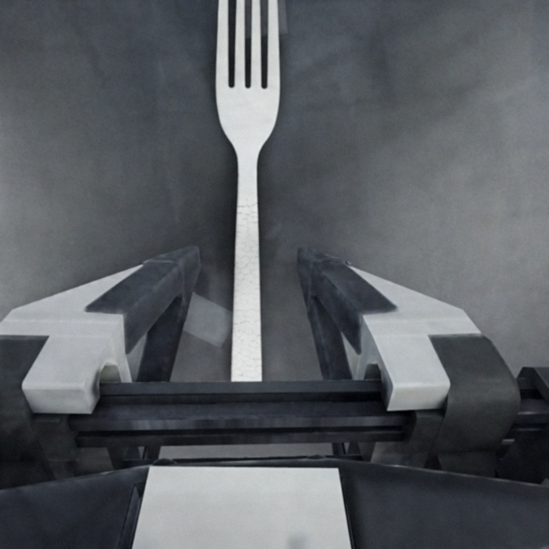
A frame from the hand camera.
Distance of the white fork at (250, 131) from the lens?
a: 410 millimetres b: 270 millimetres c: 178 millimetres
c
So how far away from us is the spot at (260, 351) in this picture?
a: 204 millimetres b: 109 millimetres c: 58 millimetres
a
Give the depth of the spot at (430, 54) relative to the camera.
a: 177 millimetres b: 101 millimetres
a
Where along the depth axis is the spot at (45, 294), counting from the camera?
a: 195 millimetres b: 350 millimetres
a
how far away is the spot at (292, 116) from the camera in this shot
a: 393 millimetres b: 1865 millimetres c: 857 millimetres d: 181 millimetres
d
